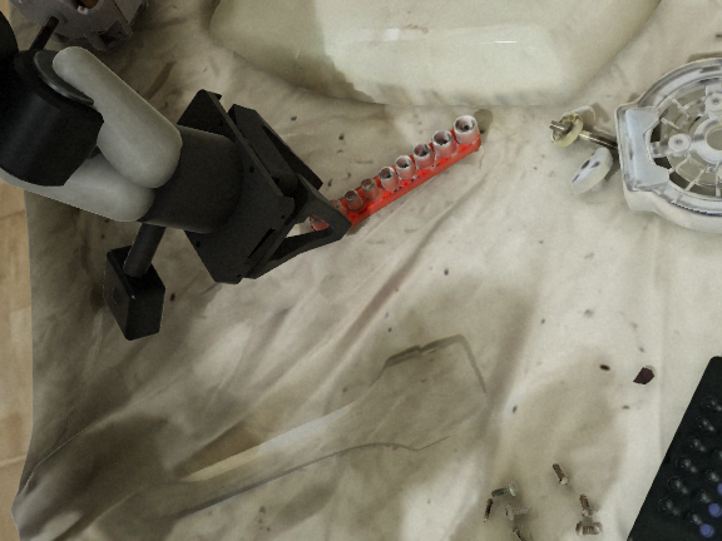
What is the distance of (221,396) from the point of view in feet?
2.437

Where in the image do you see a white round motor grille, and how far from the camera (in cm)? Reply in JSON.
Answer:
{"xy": [649, 177], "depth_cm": 72.0}

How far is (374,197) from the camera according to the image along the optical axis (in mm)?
776

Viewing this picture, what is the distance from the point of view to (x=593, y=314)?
0.710m

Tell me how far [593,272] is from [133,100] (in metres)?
0.284

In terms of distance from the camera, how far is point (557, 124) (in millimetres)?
763

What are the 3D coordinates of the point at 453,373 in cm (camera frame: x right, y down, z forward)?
(5.4, 6.0, 71.5)

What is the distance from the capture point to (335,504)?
0.694 meters

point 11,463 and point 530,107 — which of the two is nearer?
point 530,107

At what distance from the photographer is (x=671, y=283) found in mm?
706

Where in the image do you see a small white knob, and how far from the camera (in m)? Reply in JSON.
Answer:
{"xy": [602, 162], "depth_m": 0.731}

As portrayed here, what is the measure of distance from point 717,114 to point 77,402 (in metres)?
0.432

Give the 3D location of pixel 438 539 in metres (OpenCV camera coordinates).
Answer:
(0.042, 0.147, 0.669)

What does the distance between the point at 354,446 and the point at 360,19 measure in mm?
286

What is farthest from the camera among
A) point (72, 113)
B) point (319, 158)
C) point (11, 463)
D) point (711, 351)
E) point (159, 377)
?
point (11, 463)

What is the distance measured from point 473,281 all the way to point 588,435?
0.400 feet

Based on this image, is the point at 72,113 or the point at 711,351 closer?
the point at 72,113

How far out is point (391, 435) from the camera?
0.706 metres

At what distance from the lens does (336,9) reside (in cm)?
82.3
